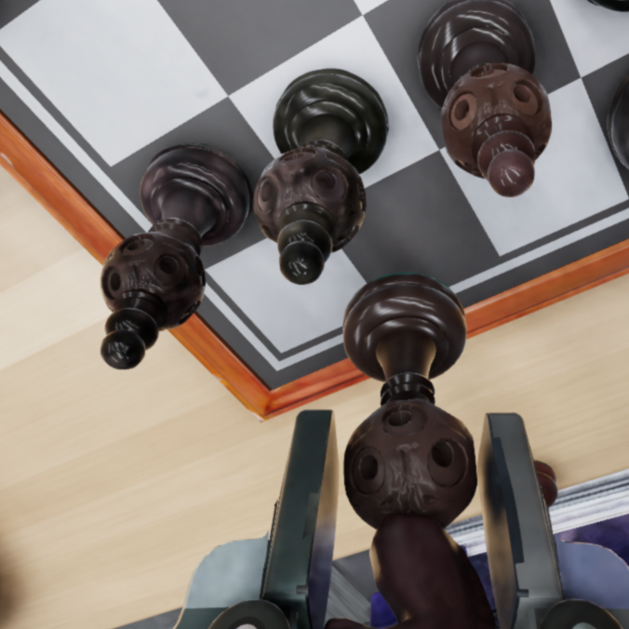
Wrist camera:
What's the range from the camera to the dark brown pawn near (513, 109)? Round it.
The dark brown pawn near (513, 109) appears at a camera distance of 10cm.
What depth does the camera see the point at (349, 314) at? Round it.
The point at (349, 314) sits 15cm from the camera.
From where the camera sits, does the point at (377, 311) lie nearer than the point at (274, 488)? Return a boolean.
True
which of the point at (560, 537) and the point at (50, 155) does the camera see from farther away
Of the point at (560, 537) and the point at (50, 155), the more remote from the camera is the point at (560, 537).
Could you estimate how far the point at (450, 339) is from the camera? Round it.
The point at (450, 339) is at a depth of 15cm.
